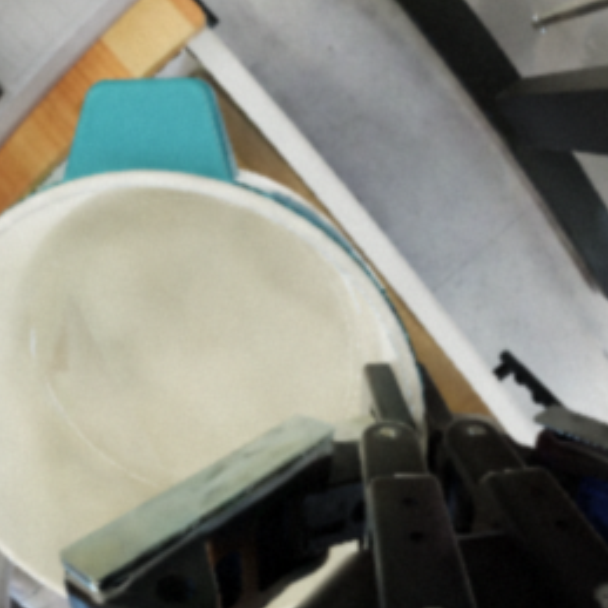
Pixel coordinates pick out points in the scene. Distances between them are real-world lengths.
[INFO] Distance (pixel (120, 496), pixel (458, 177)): 28.5 in
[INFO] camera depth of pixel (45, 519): 6.8 in
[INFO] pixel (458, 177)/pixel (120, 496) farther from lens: pixel (458, 177)
